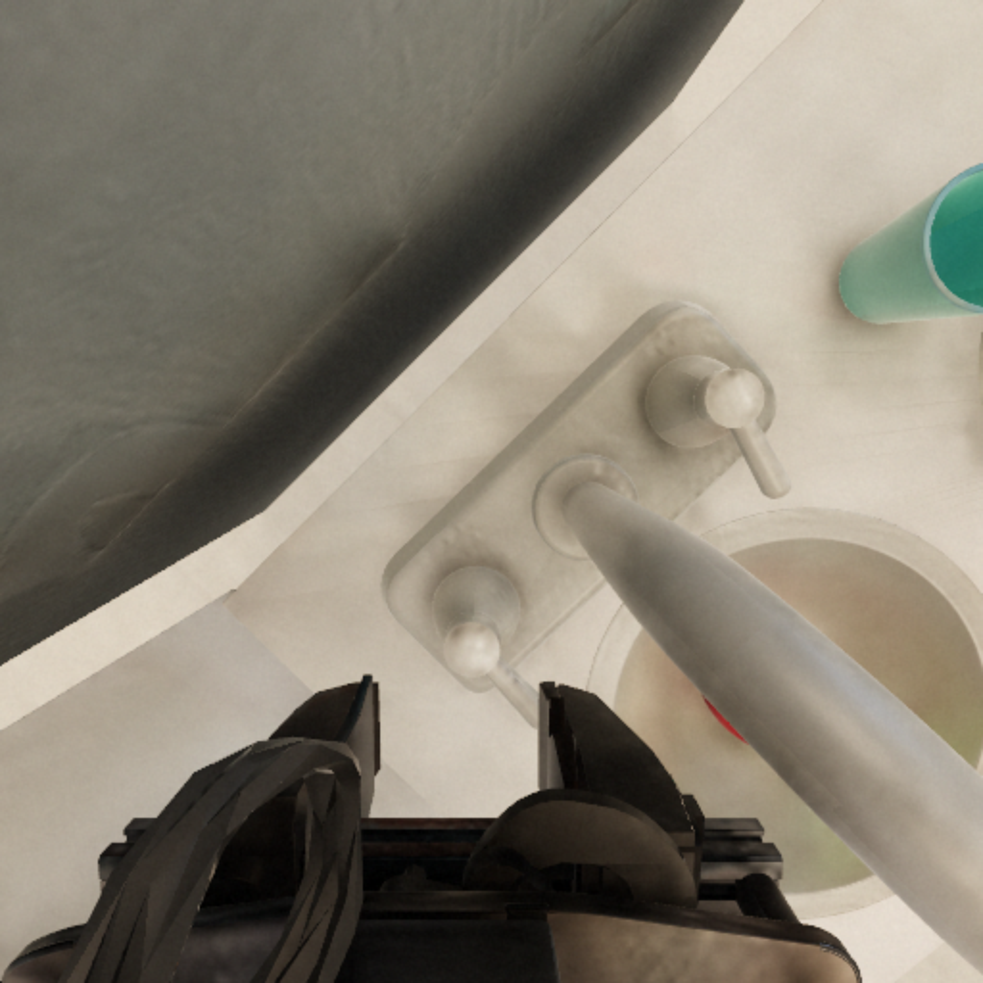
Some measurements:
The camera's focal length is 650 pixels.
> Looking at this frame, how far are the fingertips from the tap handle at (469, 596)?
2.4 in
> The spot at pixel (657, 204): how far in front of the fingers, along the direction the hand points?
3.9 in
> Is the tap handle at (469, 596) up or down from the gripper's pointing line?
Up
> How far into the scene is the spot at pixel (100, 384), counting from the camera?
6.5 in
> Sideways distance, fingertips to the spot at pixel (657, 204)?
Right by 2.5 in
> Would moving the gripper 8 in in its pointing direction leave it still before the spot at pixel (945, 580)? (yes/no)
No
